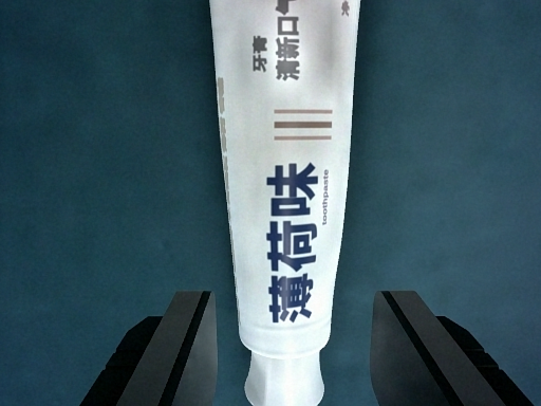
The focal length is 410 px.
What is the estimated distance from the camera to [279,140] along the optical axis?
0.13 metres

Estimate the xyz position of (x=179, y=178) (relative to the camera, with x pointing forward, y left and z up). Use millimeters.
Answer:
(158, 35, 10)

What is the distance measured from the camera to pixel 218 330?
175mm

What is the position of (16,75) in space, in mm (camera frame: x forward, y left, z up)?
(148, 93, 46)

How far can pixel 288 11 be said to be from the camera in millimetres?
126

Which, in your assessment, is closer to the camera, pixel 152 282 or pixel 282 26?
pixel 282 26

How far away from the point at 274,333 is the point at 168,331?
0.08 metres

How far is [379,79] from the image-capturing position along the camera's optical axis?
0.15 meters

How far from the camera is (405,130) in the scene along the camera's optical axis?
153 mm

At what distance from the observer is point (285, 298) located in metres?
0.14

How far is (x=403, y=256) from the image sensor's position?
166 mm

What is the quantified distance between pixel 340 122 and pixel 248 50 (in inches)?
1.46

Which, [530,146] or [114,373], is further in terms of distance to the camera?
[530,146]

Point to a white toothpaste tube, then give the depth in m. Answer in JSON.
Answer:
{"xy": [298, 92], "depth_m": 0.127}

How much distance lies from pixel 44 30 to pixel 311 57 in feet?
0.31

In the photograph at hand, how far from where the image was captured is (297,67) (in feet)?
0.41

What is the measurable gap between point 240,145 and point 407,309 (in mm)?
78

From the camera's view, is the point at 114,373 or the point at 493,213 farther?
the point at 493,213
